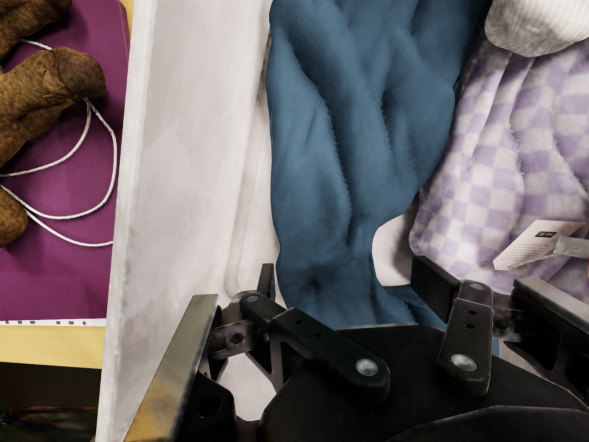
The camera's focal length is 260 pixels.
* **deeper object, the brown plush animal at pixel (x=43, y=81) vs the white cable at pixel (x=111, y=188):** the white cable
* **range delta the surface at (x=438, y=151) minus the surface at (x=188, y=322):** 3.7 in
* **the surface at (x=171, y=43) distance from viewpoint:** 3.4 in
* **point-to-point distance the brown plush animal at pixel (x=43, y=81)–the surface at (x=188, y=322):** 8.3 in
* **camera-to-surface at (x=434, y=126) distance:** 7.0 in
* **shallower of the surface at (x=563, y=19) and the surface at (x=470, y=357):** the surface at (x=470, y=357)
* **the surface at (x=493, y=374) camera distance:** 2.8 in
